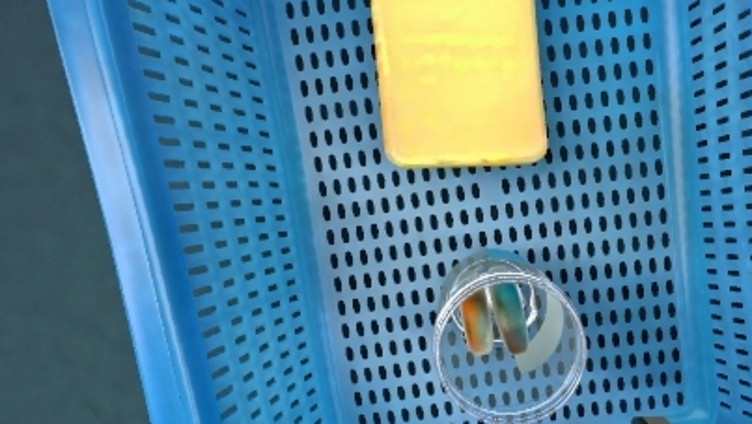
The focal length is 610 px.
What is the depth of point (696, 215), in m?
0.30
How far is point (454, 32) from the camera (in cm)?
26.1
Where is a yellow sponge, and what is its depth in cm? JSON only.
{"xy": [482, 94], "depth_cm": 26.5}
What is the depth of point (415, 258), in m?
0.30
